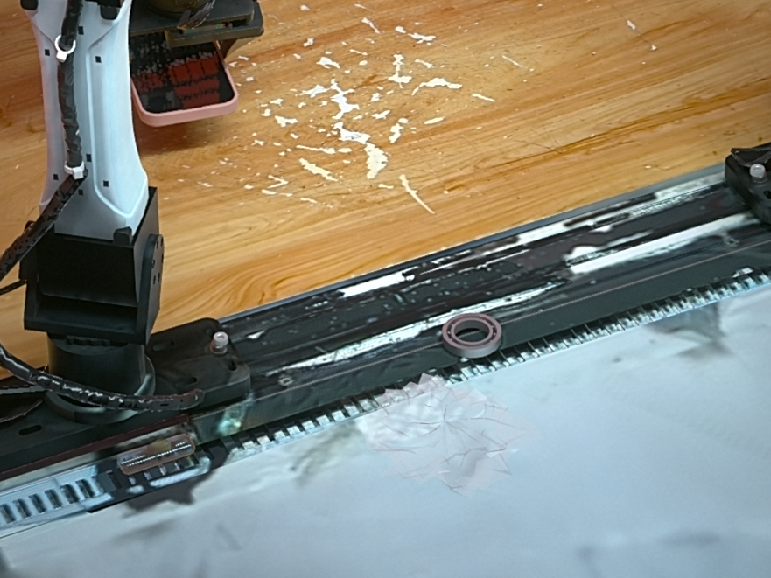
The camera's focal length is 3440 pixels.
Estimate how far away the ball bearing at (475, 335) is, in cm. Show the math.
Actual size ≈ 4.1 cm
Endpoints: (441, 335), (501, 335)
Apparent size = 501 − 441 = 60 px
Depth = focal length × actual size / apparent size = 3440 × 4.1 / 60 = 235.1 cm
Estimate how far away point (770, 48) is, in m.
2.653
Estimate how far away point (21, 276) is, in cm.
227.6
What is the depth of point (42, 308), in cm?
228.7
